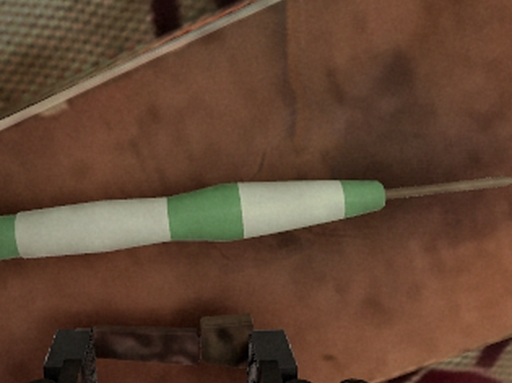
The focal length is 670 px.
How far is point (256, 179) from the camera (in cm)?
17.3
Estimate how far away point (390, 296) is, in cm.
18.6
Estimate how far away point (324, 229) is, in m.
0.179
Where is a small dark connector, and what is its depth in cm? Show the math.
Location: (111, 346)
Opposite edges: (94, 341), (199, 347)
Apparent size = sqrt((199 - 94)^2 + (347 - 341)^2) = 105 px
Actual size: about 2.5 cm
Depth = focal length * actual size / apparent size = 670 * 2.5 / 105 = 16.0 cm
